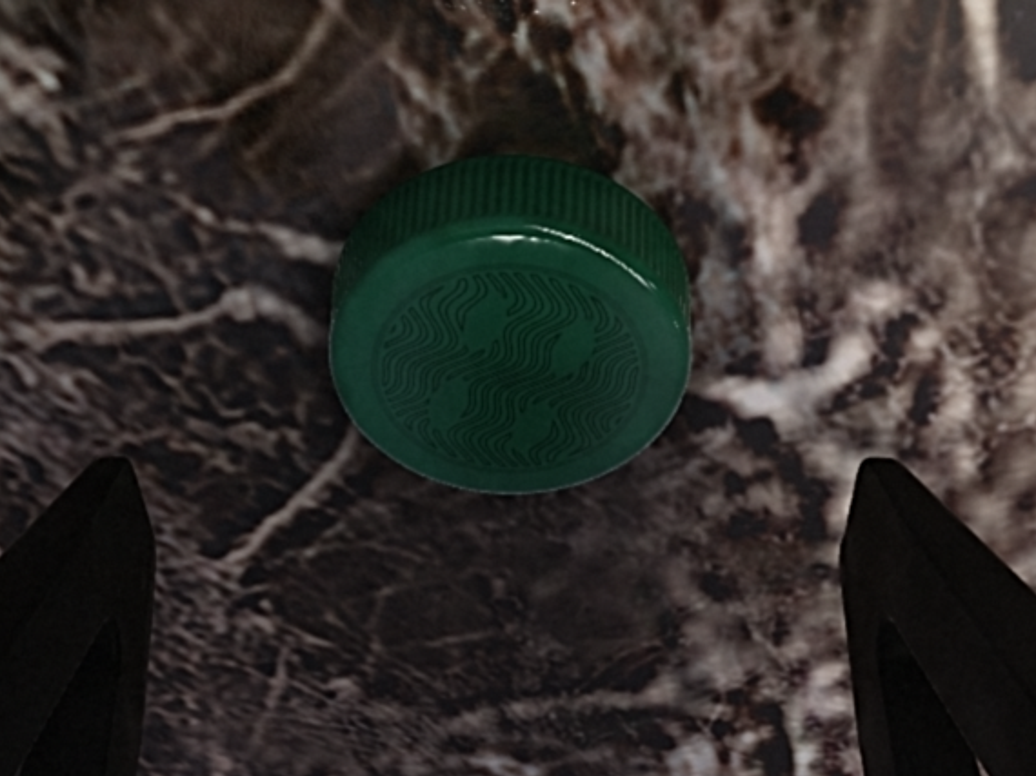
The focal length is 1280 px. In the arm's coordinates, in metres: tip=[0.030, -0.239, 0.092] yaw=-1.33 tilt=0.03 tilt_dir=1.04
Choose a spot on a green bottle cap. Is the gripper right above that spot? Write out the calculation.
Green bottle cap: pixel (457, 313)
Where the gripper would land: (504, 365)
Gap right in the picture ≈ -0.005 m
Gap up in the picture ≈ 0.007 m
Picture right, in the arm's axes = (cos(yaw), sin(yaw)) = (cos(-1.33), sin(-1.33)) = (0.238, -0.971)
Picture up, in the arm's axes = (-sin(yaw), cos(yaw)) = (0.971, 0.238)
Move = gap right × picture right + gap up × picture up = -0.005 × (0.238, -0.971) + 0.007 × (0.971, 0.238) = (0.006, 0.007) m
Target = tip + move = (0.030, -0.239) + (0.006, 0.007) = (0.036, -0.232) m
Distance to move = √(0.006² + 0.007²) = 0.009 m
Lined up (within 0.02 m)? 0.009 < 0.02, so yes
